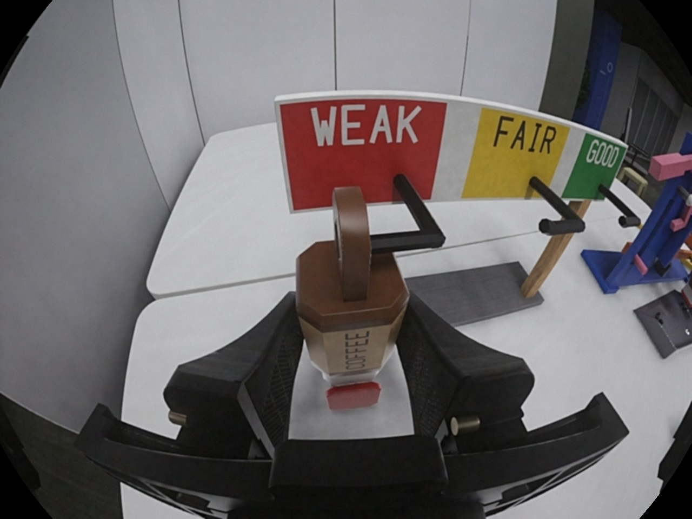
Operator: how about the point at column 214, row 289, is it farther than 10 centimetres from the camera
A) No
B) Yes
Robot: B
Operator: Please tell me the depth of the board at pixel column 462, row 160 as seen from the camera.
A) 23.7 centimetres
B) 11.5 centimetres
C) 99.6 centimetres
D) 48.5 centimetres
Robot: B
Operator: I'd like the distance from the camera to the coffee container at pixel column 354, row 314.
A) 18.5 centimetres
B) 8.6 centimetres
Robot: B
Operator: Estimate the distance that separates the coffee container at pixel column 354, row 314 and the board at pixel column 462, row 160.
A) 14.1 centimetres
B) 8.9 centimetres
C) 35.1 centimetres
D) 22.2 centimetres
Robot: B
